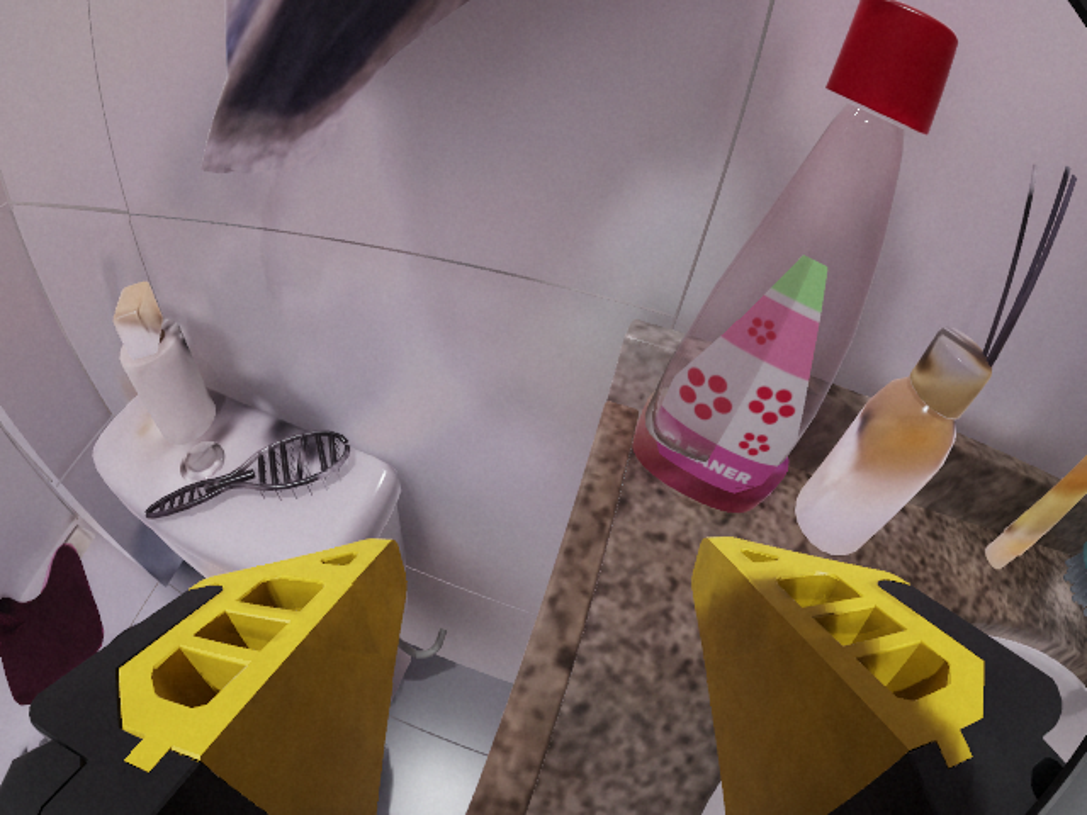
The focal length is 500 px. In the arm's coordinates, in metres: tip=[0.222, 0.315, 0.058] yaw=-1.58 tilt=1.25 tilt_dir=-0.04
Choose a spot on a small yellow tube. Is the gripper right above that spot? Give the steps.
Small yellow tube: pixel (1004, 545)
Going straight down, the gripper lands at: (517, 680)
Error right in the picture ~ 0.323 m
Error up in the picture ~ 0.043 m
Picture right, in the arm's axes = (cos(yaw), sin(yaw)) = (cos(-1.58), sin(-1.58)) = (-0.009, -1.000)
Picture up, in the arm's axes = (-sin(yaw), cos(yaw)) = (1.000, -0.009)
Move = error right * picture right + error up * picture up = 0.323 * (-0.009, -1.000) + 0.043 * (1.000, -0.009) = (0.040, -0.323) m
Goal = tip + move = (0.222, 0.315) + (0.040, -0.323) = (0.262, -0.008) m
Length of the move = sqrt(0.040**2 + (-0.323)**2) = 0.325 m
Lined up (within 0.02 m)? 0.325 >= 0.02, so no
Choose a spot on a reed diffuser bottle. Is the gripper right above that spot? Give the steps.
Reed diffuser bottle: pixel (856, 469)
Going straight down, the gripper lands at: (517, 680)
Error right in the picture ~ 0.156 m
Error up in the picture ~ 0.076 m
Picture right, in the arm's axes = (cos(yaw), sin(yaw)) = (cos(-1.58), sin(-1.58)) = (-0.009, -1.000)
Picture up, in the arm's axes = (-sin(yaw), cos(yaw)) = (1.000, -0.009)
Move = error right * picture right + error up * picture up = 0.156 * (-0.009, -1.000) + 0.076 * (1.000, -0.009) = (0.075, -0.157) m
Goal = tip + move = (0.222, 0.315) + (0.075, -0.157) = (0.297, 0.158) m
Length of the move = sqrt(0.075**2 + (-0.157)**2) = 0.174 m
Lined up (within 0.02 m)? 0.174 >= 0.02, so no
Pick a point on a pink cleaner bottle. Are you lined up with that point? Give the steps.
Pink cleaner bottle: pixel (805, 264)
Going straight down, the gripper lands at: (517, 680)
Error right in the picture ~ 0.091 m
Error up in the picture ~ 0.102 m
Picture right, in the arm's axes = (cos(yaw), sin(yaw)) = (cos(-1.58), sin(-1.58)) = (-0.009, -1.000)
Picture up, in the arm's axes = (-sin(yaw), cos(yaw)) = (1.000, -0.009)
Move = error right * picture right + error up * picture up = 0.091 * (-0.009, -1.000) + 0.102 * (1.000, -0.009) = (0.101, -0.092) m
Goal = tip + move = (0.222, 0.315) + (0.101, -0.092) = (0.323, 0.223) m
Length of the move = sqrt(0.101**2 + (-0.092)**2) = 0.137 m
Lined up (within 0.02 m)? 0.137 >= 0.02, so no
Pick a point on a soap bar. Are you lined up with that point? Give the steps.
Soap bar: pixel (143, 309)
Going straight down, the gripper lands at: (517, 680)
Error right in the picture ~ -0.335 m
Error up in the picture ~ 0.244 m
Picture right, in the arm's axes = (cos(yaw), sin(yaw)) = (cos(-1.58), sin(-1.58)) = (-0.009, -1.000)
Picture up, in the arm's axes = (-sin(yaw), cos(yaw)) = (1.000, -0.009)
Move = error right * picture right + error up * picture up = -0.335 * (-0.009, -1.000) + 0.244 * (1.000, -0.009) = (0.247, 0.333) m
Goal = tip + move = (0.222, 0.315) + (0.247, 0.333) = (0.469, 0.648) m
Length of the move = sqrt(0.247**2 + 0.333**2) = 0.415 m
Lined up (within 0.02 m)? 0.415 >= 0.02, so no
